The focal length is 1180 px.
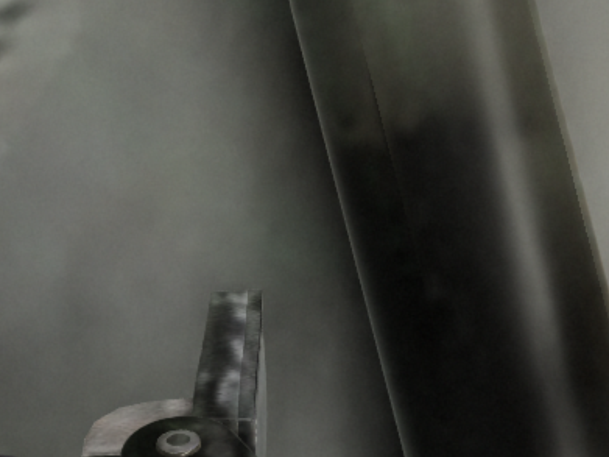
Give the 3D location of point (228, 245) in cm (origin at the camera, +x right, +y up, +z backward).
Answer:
(-1.3, -0.3, -20.5)

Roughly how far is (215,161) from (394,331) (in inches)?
1.82

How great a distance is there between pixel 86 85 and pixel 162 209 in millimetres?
24

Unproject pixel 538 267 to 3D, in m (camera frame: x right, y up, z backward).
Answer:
(0.035, -0.006, -0.174)

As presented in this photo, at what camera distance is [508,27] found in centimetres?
17.6

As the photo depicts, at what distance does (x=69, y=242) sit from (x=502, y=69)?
0.078 meters

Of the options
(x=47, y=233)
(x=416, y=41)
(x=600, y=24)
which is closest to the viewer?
(x=416, y=41)

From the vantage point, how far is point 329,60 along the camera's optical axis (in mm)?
181

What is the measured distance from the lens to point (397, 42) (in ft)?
0.569

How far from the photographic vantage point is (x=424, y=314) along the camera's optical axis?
0.177 m

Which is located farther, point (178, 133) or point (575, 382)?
point (178, 133)

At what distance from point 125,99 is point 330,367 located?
5.8cm

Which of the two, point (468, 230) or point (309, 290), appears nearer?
point (468, 230)

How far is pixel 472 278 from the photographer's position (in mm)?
173

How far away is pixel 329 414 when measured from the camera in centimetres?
20.8

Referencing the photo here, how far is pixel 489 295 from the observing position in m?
0.173

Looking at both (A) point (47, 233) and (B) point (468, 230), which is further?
(A) point (47, 233)

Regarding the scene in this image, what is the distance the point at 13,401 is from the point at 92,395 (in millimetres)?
13

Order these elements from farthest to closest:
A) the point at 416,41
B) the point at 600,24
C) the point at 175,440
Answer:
1. the point at 600,24
2. the point at 416,41
3. the point at 175,440

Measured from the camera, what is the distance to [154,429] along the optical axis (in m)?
0.123

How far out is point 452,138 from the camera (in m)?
0.173

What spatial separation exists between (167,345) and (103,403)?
0.56 inches

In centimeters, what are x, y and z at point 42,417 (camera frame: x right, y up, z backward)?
(-4.3, -3.1, -19.8)
